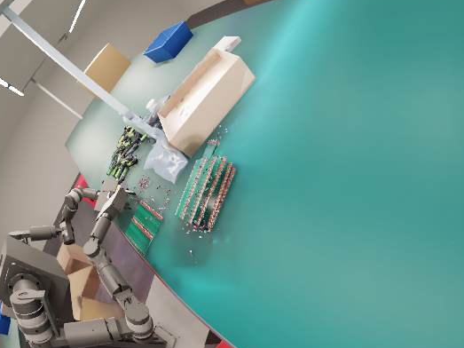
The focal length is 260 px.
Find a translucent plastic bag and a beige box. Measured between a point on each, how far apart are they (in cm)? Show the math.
Translucent plastic bag: pixel (169, 154), depth ≈ 99.4 cm
Beige box: pixel (216, 106), depth ≈ 92.9 cm
Difference in the image plane ≈ 27.1 cm
Depth difference = 99.4 - 92.9 = 6.5 cm
Total distance = sqrt(difference in the image plane^2 + depth difference^2) = sqrt(27.1^2 + 6.5^2) = 27.9 cm
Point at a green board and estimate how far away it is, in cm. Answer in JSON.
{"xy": [143, 232], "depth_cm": 87.5}
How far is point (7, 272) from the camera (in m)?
0.459
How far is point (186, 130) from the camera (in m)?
0.902
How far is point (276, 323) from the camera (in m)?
0.454
